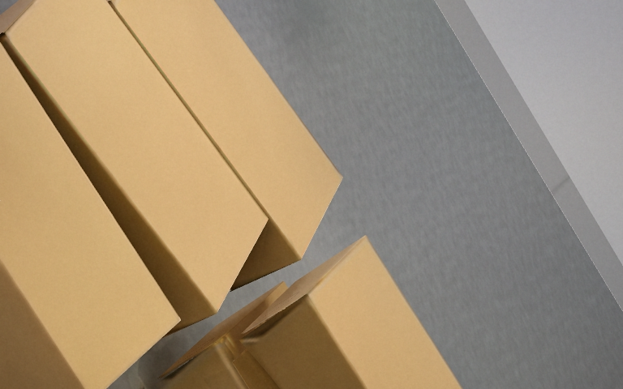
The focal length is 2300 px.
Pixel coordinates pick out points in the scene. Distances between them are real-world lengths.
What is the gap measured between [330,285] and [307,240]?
2.3 centimetres

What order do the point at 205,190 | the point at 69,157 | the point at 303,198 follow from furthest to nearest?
the point at 303,198
the point at 205,190
the point at 69,157

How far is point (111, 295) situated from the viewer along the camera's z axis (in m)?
0.88

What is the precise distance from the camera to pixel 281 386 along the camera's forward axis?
1.04m

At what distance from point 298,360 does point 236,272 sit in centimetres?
7.5

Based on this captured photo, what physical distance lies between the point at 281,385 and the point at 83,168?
166 mm

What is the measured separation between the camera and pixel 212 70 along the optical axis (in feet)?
3.44

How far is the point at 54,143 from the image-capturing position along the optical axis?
90.0cm

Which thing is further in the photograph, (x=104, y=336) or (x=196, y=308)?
(x=196, y=308)

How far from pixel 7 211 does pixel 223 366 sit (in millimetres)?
229

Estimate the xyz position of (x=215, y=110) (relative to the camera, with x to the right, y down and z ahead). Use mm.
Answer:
(-43, -38, 1031)

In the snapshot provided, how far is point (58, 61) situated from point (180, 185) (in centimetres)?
7.7

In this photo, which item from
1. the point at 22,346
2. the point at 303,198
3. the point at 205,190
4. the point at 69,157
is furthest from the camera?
the point at 303,198

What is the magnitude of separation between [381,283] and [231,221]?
122 millimetres

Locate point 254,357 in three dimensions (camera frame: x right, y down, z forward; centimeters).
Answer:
(-2.6, 7.4, 104.4)

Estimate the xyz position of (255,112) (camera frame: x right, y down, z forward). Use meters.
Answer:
(-0.026, -0.038, 1.064)

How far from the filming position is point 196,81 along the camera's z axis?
3.379 ft

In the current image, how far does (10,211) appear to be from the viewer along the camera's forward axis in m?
0.85

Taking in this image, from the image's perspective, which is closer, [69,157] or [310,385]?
[69,157]

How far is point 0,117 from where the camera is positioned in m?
0.88

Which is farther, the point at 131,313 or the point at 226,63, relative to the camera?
the point at 226,63

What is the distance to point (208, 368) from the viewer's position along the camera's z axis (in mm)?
1056

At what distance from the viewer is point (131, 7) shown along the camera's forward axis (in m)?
1.01
